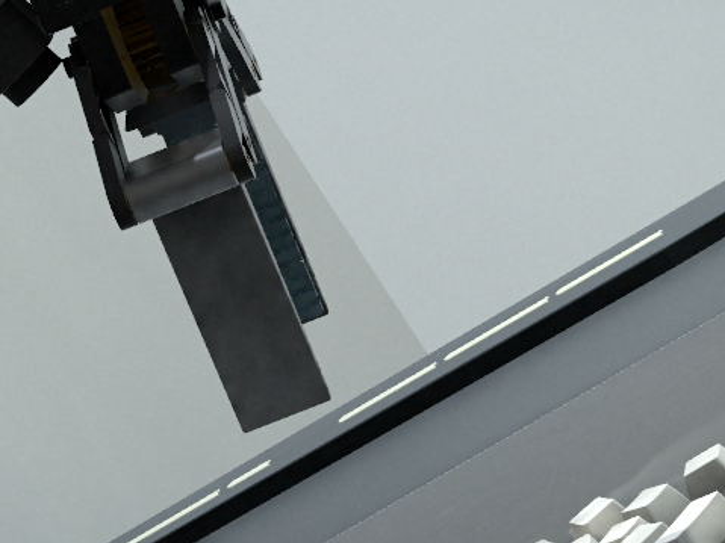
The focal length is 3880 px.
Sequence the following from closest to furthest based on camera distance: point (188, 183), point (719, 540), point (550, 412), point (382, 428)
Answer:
1. point (188, 183)
2. point (719, 540)
3. point (550, 412)
4. point (382, 428)

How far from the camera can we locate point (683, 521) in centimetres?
126.5

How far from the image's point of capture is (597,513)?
4.358 feet

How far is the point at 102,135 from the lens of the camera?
947 mm

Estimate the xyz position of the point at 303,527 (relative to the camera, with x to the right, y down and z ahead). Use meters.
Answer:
(-0.024, 0.105, 1.597)

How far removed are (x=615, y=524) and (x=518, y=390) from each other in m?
0.265

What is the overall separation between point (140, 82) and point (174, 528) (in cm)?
71.4

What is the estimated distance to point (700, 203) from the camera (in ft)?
5.417

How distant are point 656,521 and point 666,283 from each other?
31.1cm

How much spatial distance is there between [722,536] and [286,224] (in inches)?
10.48

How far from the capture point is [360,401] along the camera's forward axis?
1688mm

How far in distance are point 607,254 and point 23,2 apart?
27.23 inches

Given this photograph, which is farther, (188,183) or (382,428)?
(382,428)

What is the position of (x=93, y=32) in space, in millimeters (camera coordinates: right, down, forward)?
(-67, -59, 958)

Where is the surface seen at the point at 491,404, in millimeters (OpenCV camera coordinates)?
(53, 55, 1596)

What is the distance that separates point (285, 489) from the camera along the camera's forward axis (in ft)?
5.469

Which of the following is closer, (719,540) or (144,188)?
(144,188)

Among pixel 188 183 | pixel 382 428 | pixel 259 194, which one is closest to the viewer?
pixel 188 183

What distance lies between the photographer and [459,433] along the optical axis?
5.201 feet

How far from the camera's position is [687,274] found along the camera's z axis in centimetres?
159.8

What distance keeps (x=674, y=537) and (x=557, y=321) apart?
38.7 centimetres

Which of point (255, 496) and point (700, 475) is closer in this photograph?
point (700, 475)

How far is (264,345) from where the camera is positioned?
967 mm
